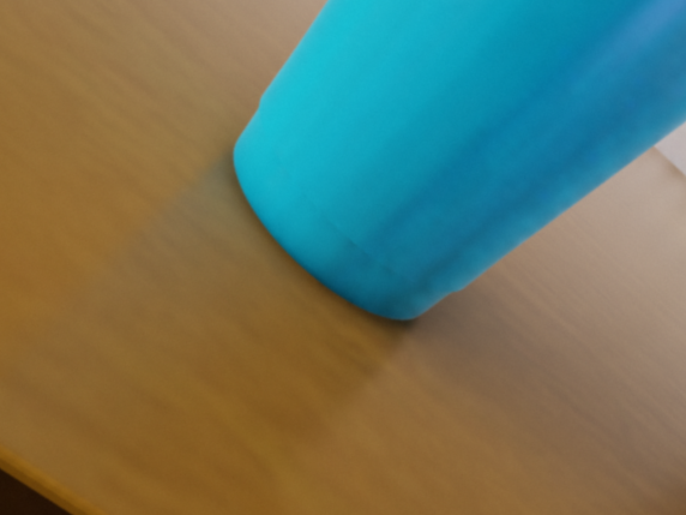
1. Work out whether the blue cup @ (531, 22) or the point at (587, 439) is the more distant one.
the point at (587, 439)
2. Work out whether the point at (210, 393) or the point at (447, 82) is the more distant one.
the point at (447, 82)
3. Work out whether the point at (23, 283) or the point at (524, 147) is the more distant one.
the point at (524, 147)
